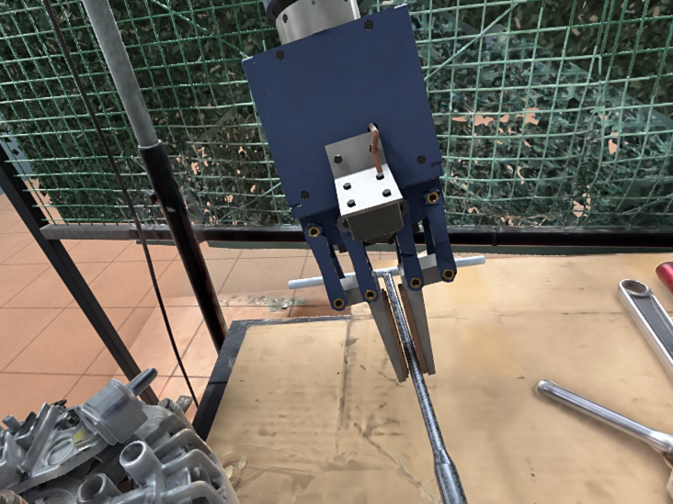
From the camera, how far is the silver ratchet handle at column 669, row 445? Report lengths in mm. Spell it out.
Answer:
Two hundred thirty-eight millimetres.
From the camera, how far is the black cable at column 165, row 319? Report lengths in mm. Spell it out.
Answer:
Six hundred thirty-eight millimetres.
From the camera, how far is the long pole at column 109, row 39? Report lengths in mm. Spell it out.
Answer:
Three hundred ninety-three millimetres.
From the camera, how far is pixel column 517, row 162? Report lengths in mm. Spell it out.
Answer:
Four hundred fifty-seven millimetres.
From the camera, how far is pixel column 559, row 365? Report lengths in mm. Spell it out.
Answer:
Three hundred fourteen millimetres.
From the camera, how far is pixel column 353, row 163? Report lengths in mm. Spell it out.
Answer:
One hundred eighty-seven millimetres.
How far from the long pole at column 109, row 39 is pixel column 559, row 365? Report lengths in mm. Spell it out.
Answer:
Five hundred thirty-eight millimetres.
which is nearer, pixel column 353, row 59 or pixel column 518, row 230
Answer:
Pixel column 353, row 59.
